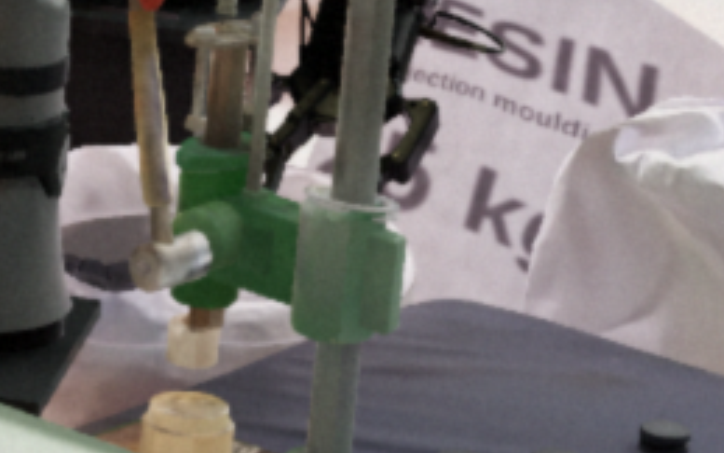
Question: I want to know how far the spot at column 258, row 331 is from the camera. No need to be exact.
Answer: 4.0 metres

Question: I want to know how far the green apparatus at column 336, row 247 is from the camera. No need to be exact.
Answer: 3.4 metres

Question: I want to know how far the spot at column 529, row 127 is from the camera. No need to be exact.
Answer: 4.4 metres

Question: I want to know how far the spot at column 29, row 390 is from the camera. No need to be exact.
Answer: 3.7 metres

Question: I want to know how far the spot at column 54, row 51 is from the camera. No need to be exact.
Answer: 3.7 metres

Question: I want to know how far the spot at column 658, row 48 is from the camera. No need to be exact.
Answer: 4.4 metres

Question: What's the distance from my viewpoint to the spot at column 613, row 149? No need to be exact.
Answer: 4.1 metres

